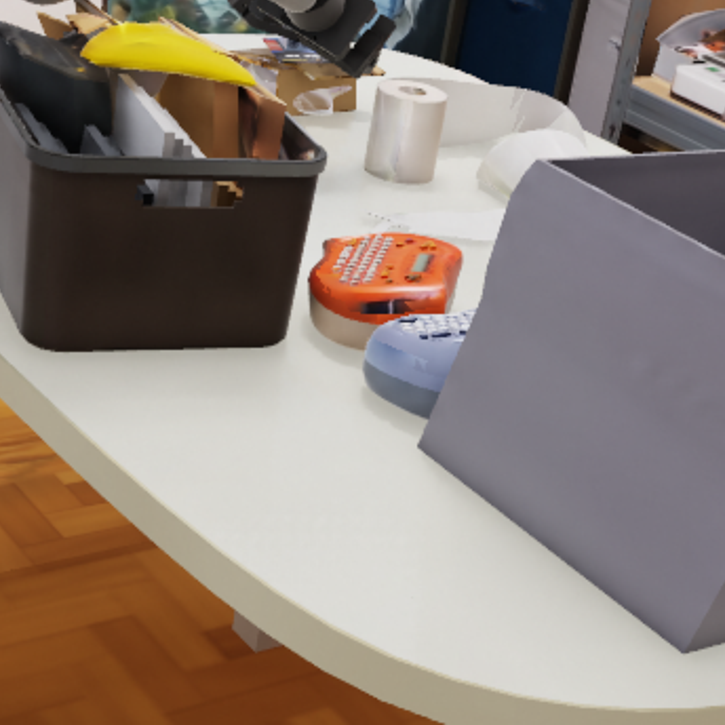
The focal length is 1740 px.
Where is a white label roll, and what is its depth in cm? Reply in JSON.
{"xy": [424, 106], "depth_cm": 171.7}
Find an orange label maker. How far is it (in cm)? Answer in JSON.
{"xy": [388, 279], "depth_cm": 136.0}
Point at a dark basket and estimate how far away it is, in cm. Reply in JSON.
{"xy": [123, 249], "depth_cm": 124.8}
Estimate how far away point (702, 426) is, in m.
1.015
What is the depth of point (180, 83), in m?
1.396
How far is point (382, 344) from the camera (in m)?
1.271
